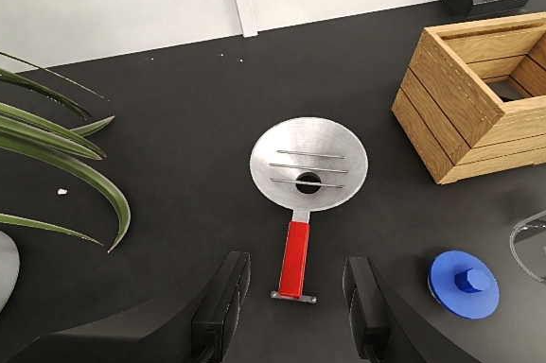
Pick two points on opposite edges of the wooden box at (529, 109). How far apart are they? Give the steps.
Actual size: about 16.5 cm
Edges: (510, 16), (541, 163)
Size in the image = sqrt((541 - 510)^2 + (163 - 16)^2) = 150 px
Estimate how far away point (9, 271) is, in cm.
20.6
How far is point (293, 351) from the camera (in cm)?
18.5
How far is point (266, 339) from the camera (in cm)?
18.9
